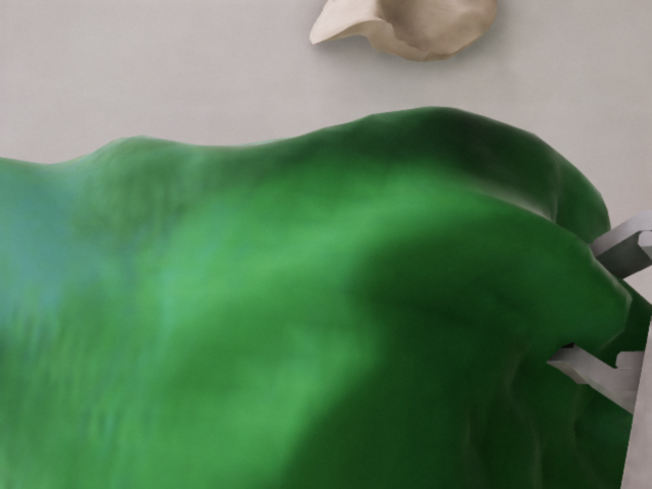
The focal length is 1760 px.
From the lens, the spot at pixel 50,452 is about 58.2cm away.
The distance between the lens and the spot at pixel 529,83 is 87.3cm.
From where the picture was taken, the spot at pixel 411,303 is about 54.7cm away.
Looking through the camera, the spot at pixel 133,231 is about 61.9cm away.
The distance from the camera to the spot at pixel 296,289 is 55.7cm.
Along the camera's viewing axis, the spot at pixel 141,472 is 55.3cm out.
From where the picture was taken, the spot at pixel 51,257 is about 62.5cm away.
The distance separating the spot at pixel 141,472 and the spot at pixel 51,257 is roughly 10.6cm.
